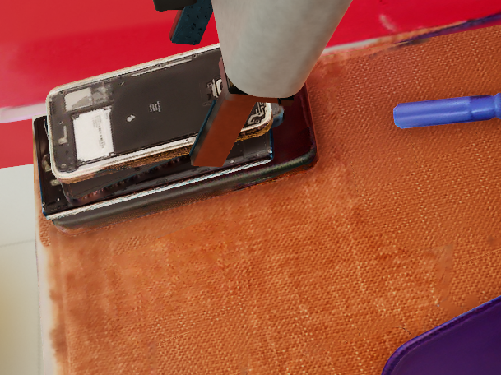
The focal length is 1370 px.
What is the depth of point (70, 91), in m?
0.877
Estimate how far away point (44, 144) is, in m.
0.884
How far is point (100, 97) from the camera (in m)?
0.868
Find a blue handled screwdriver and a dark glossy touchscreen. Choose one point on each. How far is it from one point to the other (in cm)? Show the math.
Blue handled screwdriver: pixel (466, 108), depth ≈ 82.0 cm
Dark glossy touchscreen: pixel (299, 148), depth ≈ 84.3 cm
Difference in the image plane ≈ 10.1 cm
Depth difference = 84.3 − 82.0 = 2.3 cm
Distance = √(difference in the image plane² + depth difference²) = √(10.1² + 2.3²) = 10.4 cm
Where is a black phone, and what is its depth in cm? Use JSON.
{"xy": [101, 186], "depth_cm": 84.6}
